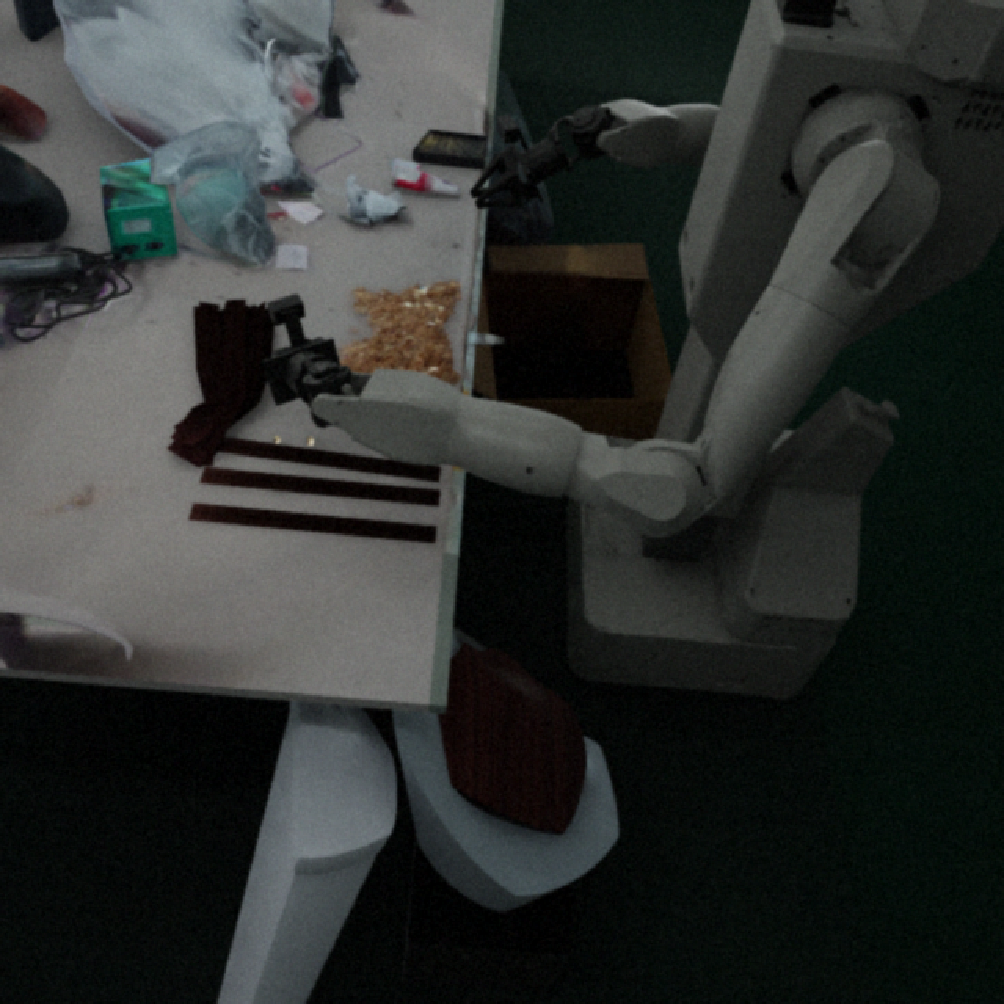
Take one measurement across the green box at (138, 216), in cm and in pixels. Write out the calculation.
Real span ~ 16.3 cm
Endpoints: (130, 161), (144, 258)
Span in pixels = sqrt((144 - 130)**2 + (258 - 161)**2) = 98 px
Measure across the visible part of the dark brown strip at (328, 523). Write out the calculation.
Real span ~ 32.9 cm
Endpoints: (191, 511), (436, 534)
Span in pixels = sqrt((436 - 191)**2 + (534 - 511)**2) = 246 px
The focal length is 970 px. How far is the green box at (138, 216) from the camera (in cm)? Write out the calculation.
Depth = focal length * real span / span in pixels = 970 * 16.3 / 98 = 161.3 cm
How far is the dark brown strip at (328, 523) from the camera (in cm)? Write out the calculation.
Depth = focal length * real span / span in pixels = 970 * 32.9 / 246 = 129.7 cm
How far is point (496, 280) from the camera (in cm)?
250.1
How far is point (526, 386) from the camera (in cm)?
259.5
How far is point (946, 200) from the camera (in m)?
1.287
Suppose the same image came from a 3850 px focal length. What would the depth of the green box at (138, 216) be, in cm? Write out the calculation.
Depth = focal length * real span / span in pixels = 3850 * 16.3 / 98 = 640.4 cm
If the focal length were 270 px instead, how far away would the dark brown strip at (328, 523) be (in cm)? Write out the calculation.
Depth = focal length * real span / span in pixels = 270 * 32.9 / 246 = 36.1 cm
